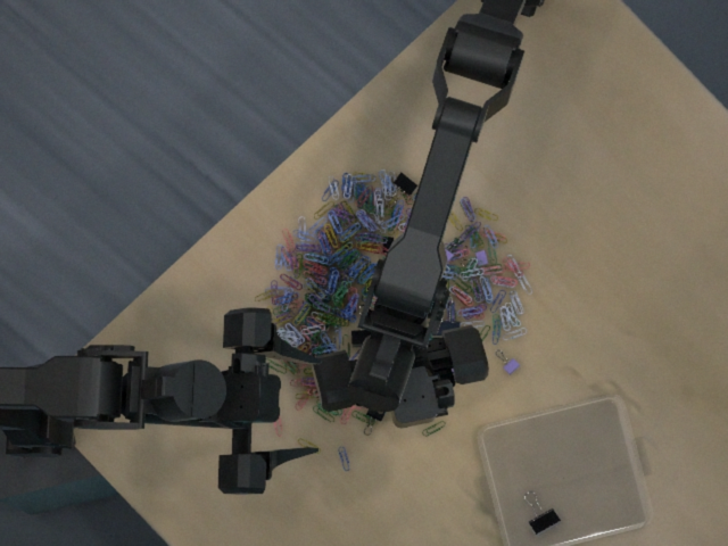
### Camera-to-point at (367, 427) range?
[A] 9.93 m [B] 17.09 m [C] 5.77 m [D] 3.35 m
D

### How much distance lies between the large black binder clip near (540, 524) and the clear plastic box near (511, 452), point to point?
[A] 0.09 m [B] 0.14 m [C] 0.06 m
A

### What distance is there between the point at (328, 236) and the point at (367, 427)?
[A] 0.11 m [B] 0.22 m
B

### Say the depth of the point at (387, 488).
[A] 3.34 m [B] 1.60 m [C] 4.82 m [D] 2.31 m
A

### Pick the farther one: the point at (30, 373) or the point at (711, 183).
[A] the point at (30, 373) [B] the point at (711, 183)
B

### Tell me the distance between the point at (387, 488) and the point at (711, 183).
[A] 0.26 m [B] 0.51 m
B

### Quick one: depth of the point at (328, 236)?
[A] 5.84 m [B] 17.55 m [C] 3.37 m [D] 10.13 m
C

